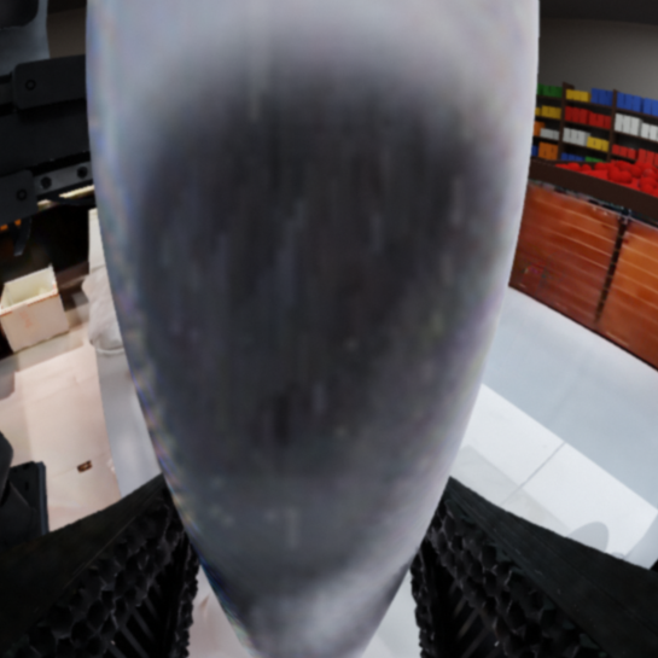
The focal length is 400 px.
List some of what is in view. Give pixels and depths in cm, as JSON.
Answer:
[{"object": "thin white roll", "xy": [321, 141], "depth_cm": 2.2}]

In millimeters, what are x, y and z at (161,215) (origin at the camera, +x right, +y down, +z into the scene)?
(-12, -8, 26)

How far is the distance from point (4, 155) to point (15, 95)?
0.026m

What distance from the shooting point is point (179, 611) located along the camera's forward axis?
0.208 feet

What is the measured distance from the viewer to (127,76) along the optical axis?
0.87 inches

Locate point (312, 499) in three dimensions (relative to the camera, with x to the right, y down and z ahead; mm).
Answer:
(-2, 18, 39)

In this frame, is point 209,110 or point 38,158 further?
point 38,158

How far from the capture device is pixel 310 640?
2.72 inches

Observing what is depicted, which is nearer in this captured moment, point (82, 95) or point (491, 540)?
point (491, 540)

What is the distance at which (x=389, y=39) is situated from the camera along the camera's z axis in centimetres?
1.9

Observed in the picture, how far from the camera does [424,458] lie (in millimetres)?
42

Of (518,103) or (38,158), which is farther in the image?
(38,158)

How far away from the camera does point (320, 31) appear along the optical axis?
0.019m

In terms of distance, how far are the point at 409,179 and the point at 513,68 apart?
0.046 feet

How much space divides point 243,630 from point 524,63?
11.8 cm

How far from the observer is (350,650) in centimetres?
8.5

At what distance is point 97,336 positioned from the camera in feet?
2.440
